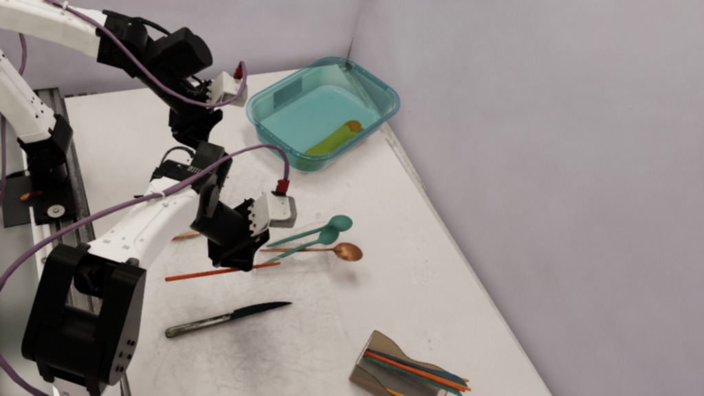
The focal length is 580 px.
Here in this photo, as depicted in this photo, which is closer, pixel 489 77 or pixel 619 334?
pixel 619 334

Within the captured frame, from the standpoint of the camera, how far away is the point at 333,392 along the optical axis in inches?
39.60

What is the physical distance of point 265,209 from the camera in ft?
2.85

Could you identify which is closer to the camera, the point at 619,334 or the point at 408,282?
the point at 619,334

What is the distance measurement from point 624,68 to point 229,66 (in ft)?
3.21

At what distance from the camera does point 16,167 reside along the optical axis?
46.21 inches

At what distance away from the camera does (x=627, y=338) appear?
0.92 m

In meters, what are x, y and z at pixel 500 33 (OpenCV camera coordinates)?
(0.272, -0.301, 1.055)

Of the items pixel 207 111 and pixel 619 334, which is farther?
pixel 207 111

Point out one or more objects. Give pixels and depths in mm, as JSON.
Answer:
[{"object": "blue plastic bin", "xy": [301, 111], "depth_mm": 1453}, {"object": "teal spoon", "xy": [331, 234], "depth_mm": 1145}, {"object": "green knife", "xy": [431, 382], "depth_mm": 992}, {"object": "copper spoon", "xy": [351, 252], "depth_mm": 1112}]

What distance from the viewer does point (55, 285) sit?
558mm

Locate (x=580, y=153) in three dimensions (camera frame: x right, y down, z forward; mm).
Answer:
(368, -71, 931)

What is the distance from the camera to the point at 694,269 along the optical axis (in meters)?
0.79

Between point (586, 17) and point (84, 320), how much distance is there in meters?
0.79

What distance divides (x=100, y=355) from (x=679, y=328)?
0.76 meters

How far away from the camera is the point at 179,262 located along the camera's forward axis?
1108mm

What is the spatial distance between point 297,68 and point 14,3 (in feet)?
2.69

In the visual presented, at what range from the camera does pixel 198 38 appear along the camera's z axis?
0.96 metres
